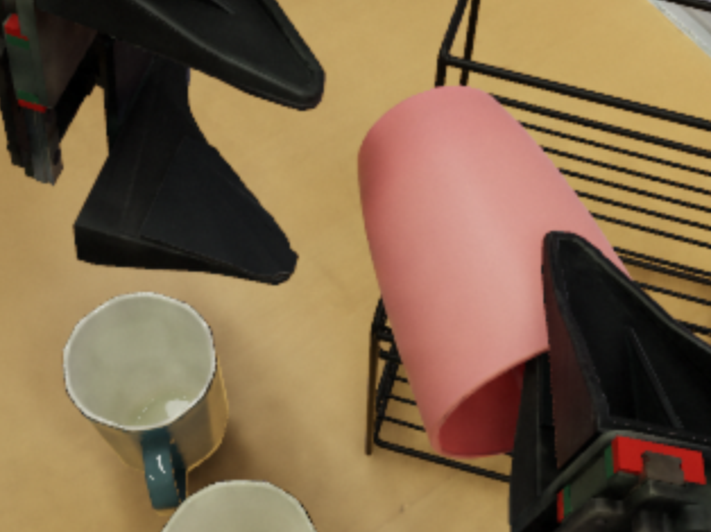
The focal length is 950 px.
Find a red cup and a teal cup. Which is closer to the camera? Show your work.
Red cup: pixel (426, 157), depth ≈ 29.1 cm
Teal cup: pixel (118, 374), depth ≈ 59.0 cm
Depths: 29.1 < 59.0
Closer to the camera: red cup
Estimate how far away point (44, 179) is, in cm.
33.0
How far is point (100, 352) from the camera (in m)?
0.56
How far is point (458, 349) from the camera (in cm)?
26.5
